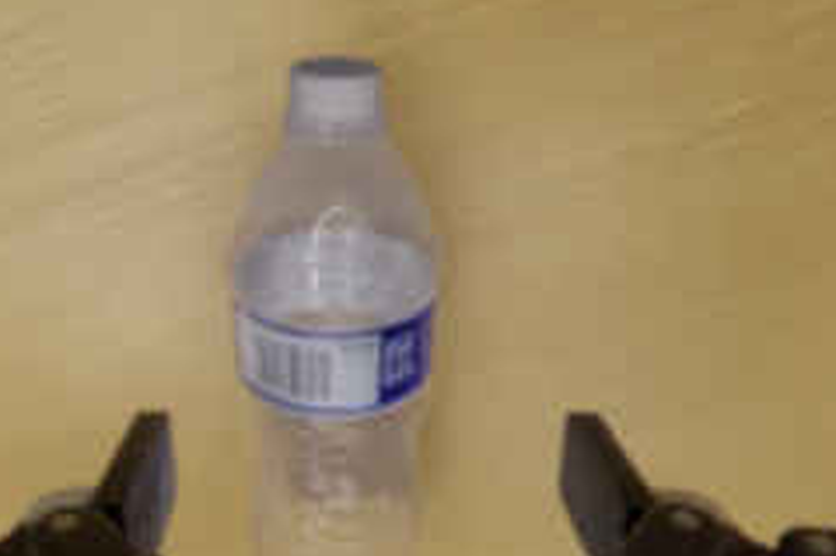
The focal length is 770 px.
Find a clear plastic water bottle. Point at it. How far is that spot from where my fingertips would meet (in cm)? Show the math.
Where the fingertips would meet: at (367, 417), depth ≈ 18.4 cm
Clear plastic water bottle: at (358, 211), depth ≈ 20.9 cm
Forward = object depth - fingertip depth = 20.9 - 18.4 = 2.5 cm
Right of the fingertips ≈ -0.2 cm
Down from the fingertips ≈ -5.1 cm
Distance = √(forward² + right² + down²) = √(2.5² + (-0.2)² + (-5.1)²) = 5.7 cm
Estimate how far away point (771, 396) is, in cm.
31.3
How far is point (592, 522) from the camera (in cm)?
15.0
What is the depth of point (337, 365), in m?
0.22
